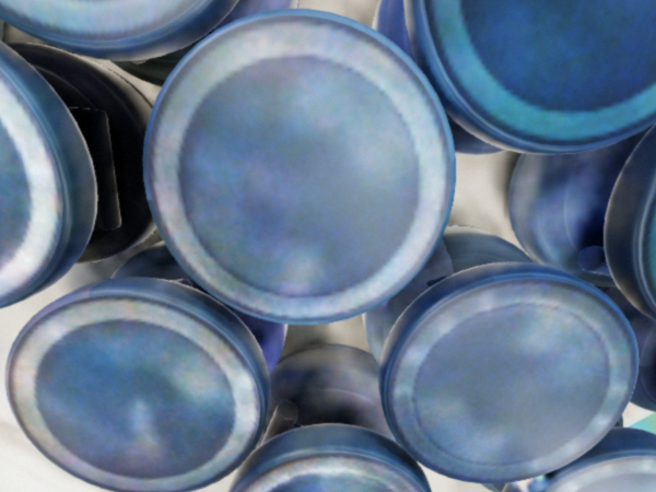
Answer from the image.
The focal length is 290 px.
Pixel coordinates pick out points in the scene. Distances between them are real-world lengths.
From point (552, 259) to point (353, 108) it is 82 mm.
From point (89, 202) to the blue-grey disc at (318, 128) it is 51 mm.
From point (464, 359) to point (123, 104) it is 108 mm.
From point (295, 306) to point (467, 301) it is 37 mm.
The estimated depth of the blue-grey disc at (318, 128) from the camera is 53 mm.
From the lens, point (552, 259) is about 91 mm away.
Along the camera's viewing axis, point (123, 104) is 77 mm out.
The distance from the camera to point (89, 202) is 62 mm.
